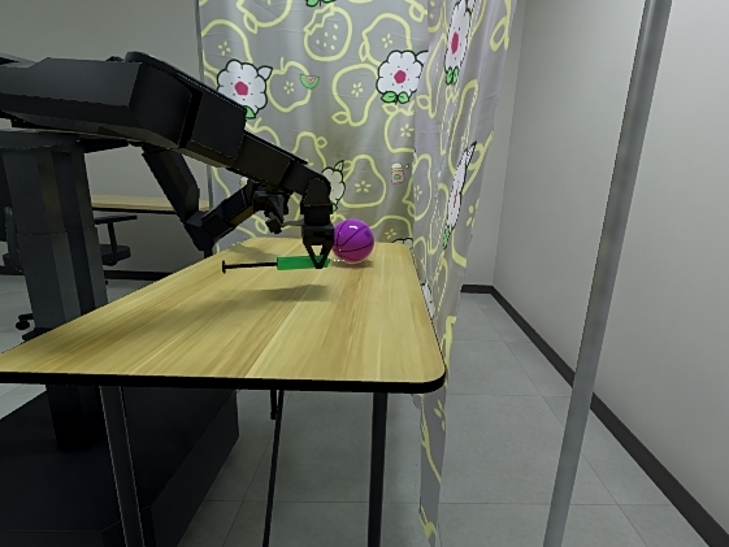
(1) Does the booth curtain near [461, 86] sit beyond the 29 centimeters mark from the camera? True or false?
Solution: True.
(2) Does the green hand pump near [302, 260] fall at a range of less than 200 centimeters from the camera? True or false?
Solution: True.
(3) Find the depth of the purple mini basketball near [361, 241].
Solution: About 103.1 centimeters.
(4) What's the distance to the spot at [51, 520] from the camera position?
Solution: About 87.3 centimeters.
